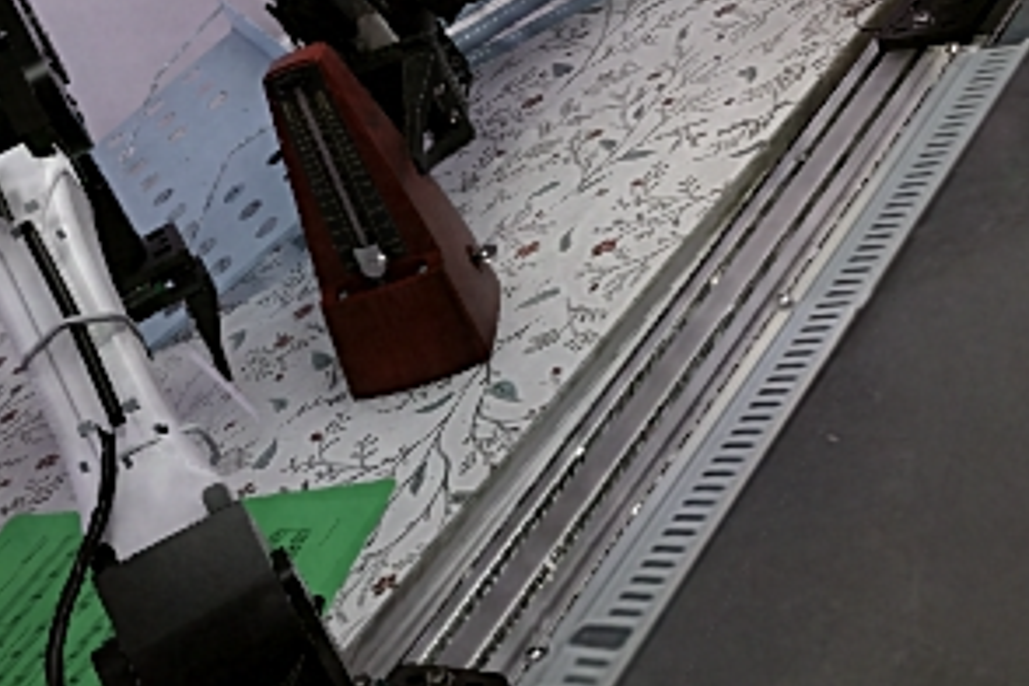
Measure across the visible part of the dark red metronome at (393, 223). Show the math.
Actual span ≈ 18.4 cm
Endpoints: (356, 77), (434, 380)
Apparent span = √((434 − 356)² + (380 − 77)²) = 313 px
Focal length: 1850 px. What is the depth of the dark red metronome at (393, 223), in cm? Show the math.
Depth = focal length × actual span ÷ apparent span = 1850 × 18.4 ÷ 313 = 108.8 cm
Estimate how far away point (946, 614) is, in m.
0.76
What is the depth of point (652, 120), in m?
1.30
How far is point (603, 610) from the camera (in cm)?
84.8
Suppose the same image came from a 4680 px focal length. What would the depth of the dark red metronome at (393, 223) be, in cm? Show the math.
Depth = focal length × actual span ÷ apparent span = 4680 × 18.4 ÷ 313 = 275.1 cm
